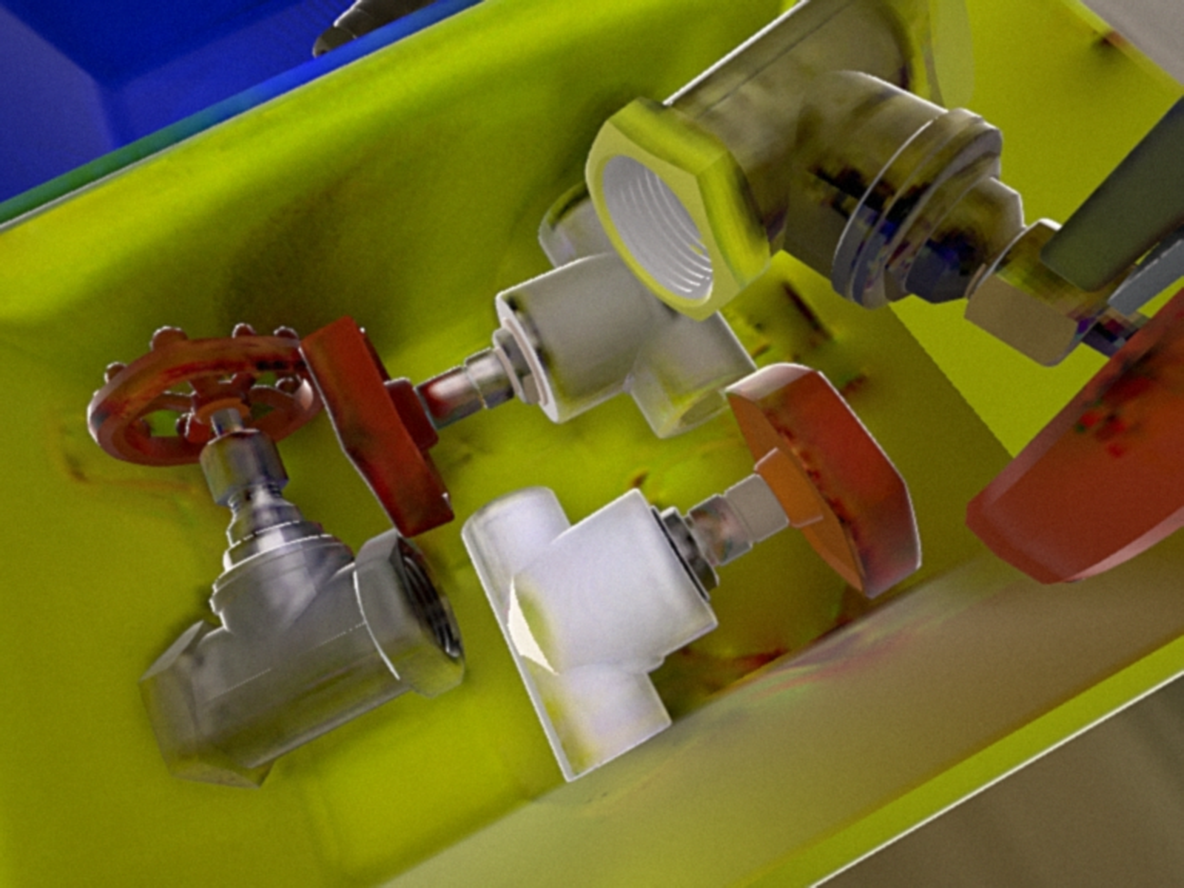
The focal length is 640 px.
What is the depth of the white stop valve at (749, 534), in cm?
13.6
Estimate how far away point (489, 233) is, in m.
0.19
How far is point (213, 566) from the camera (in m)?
0.18
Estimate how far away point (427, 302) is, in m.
0.20
